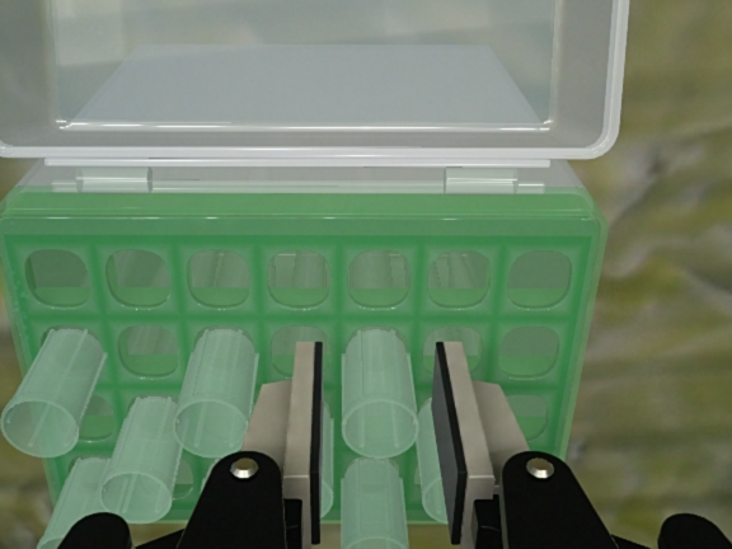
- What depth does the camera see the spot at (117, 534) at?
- 11 cm
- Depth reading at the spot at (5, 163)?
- 30 cm
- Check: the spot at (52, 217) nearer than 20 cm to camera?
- Yes
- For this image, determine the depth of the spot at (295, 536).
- 13 cm
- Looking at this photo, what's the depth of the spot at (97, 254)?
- 17 cm
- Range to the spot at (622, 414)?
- 36 cm
